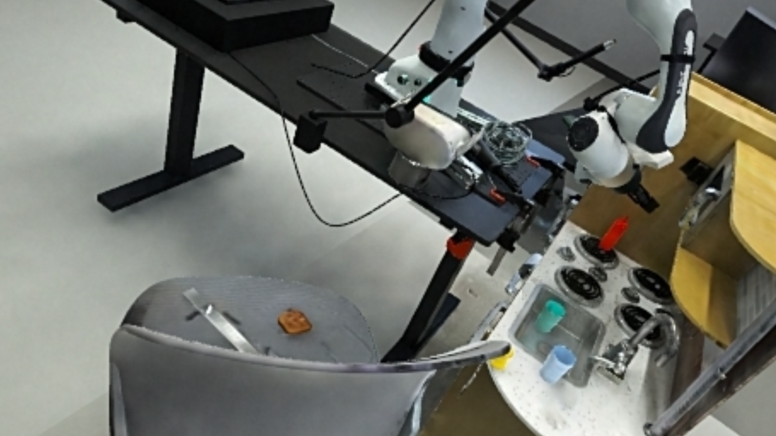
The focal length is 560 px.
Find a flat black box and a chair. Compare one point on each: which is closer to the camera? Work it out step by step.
Flat black box: at (185, 11), depth ≈ 138.4 cm
Chair: at (297, 394), depth ≈ 72.5 cm
Compare the depths: 72.5 < 138.4
Closer to the camera: chair
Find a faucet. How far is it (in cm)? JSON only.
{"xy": [676, 332], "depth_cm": 105.7}
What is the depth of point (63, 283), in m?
1.55
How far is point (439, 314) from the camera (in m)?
1.89
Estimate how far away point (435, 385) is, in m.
1.73
